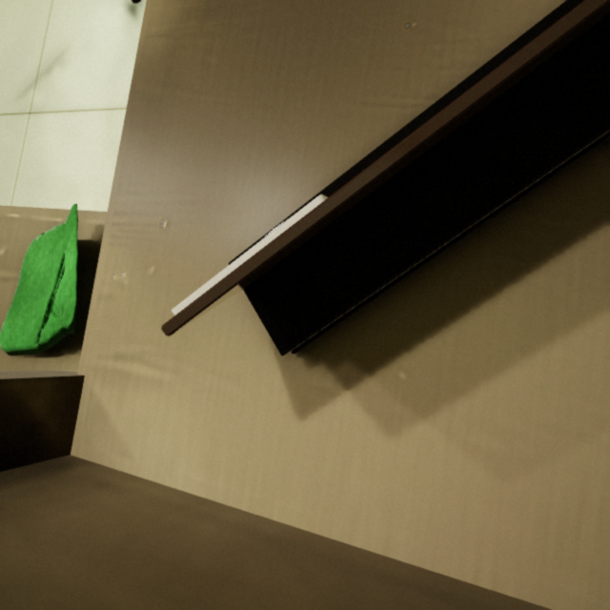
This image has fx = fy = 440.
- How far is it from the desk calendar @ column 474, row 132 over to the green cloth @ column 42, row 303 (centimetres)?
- 41.8 centimeters.
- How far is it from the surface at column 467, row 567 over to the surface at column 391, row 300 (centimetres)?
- 15.3 centimeters.
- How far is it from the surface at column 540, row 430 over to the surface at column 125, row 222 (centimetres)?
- 32.1 centimeters.
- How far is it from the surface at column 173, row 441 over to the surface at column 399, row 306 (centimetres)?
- 18.4 centimeters.
